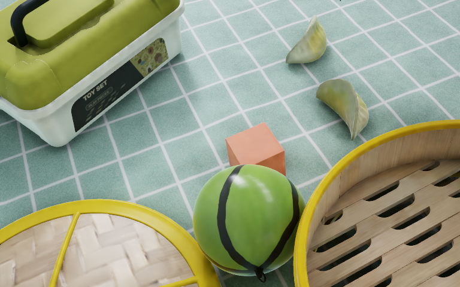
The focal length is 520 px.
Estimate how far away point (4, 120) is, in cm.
49.3
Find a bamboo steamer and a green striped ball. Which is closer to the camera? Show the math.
Bamboo steamer: pixel (424, 149), depth ≈ 37.1 cm
Green striped ball: pixel (256, 202), depth ≈ 31.7 cm
Compare the depths: 31.7 < 37.1
Answer: green striped ball
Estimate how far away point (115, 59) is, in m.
0.445
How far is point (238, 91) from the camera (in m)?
0.485
